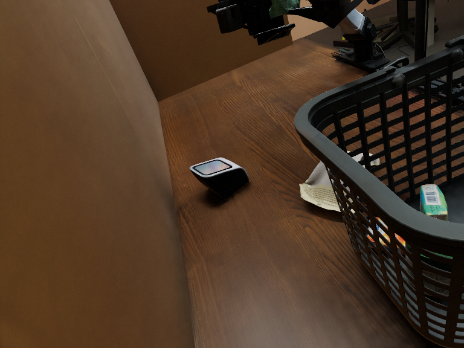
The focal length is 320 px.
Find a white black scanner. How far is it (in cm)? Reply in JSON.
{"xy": [214, 175], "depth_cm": 74.7}
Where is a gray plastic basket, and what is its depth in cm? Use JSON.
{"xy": [436, 318], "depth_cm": 41.9}
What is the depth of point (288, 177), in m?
0.789
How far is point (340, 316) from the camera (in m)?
0.487
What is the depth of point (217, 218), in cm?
75.4
